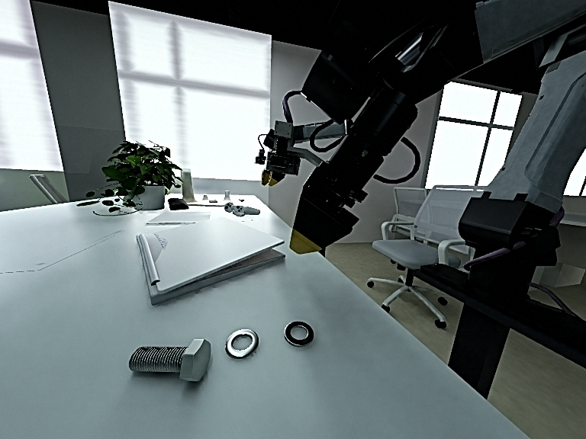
the large steel washer @ <294, 342> camera distance (cm) ... 20.9
the green plant @ <154, 193> vs pixel <487, 248> depth delta (cm) ... 68.4
shallower of the white flat rectangular sheet @ <185, 218> and pixel <387, 316> ... pixel <387, 316>
Euclidean distance the large steel bolt @ <152, 357> to the green plant @ <154, 193> (cm) ... 103.4
depth reading for the white controller @ <242, 210> (cm) ... 95.7
depth reading for the chair @ <444, 221> (cm) ... 142.6
closer one (the large steel bolt @ <152, 357>, the open laptop @ <179, 262>) ... large steel bolt
pixel <210, 400> distance from lens (cm) ... 15.4
